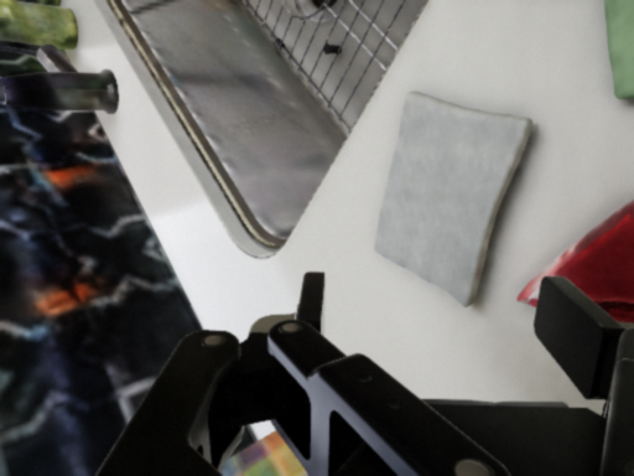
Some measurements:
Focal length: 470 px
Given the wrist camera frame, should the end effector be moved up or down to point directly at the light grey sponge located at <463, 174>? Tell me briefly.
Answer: In the picture, up.
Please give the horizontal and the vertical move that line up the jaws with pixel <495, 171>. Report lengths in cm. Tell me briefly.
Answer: About 4.6 centimeters to the right and 2.7 centimeters up.
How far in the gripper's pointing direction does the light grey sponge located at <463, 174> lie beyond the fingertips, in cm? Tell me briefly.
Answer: Roughly 9.4 centimeters.
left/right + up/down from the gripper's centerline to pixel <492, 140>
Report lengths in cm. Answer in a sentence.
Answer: Move 4.5 centimeters to the right and 4.1 centimeters up.
